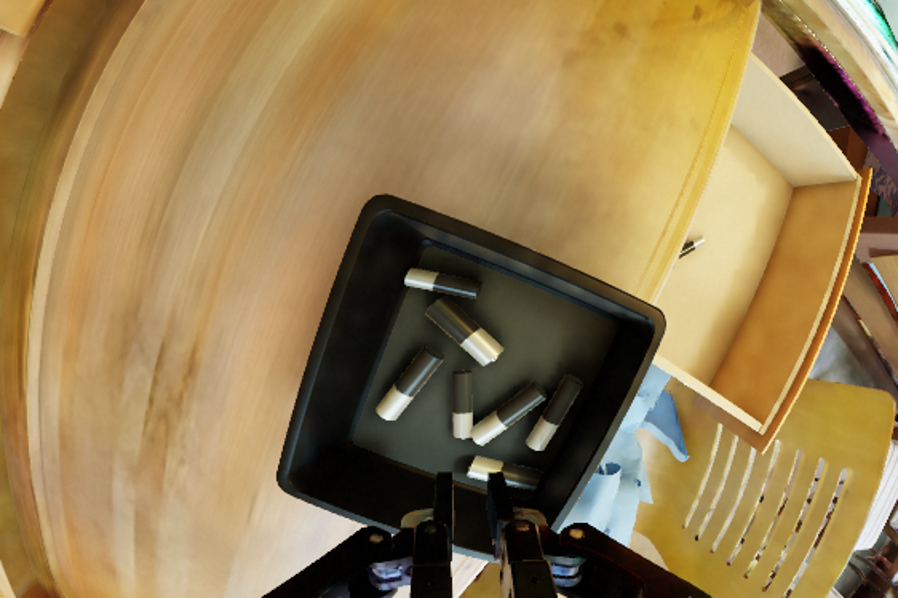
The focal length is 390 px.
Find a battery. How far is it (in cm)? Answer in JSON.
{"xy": [408, 379], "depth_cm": 22.3}
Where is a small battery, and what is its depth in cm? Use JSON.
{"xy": [462, 384], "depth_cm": 22.9}
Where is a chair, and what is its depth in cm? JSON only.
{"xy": [846, 421], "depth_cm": 29.0}
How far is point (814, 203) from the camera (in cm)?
32.2
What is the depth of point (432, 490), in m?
0.24
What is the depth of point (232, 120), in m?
0.21
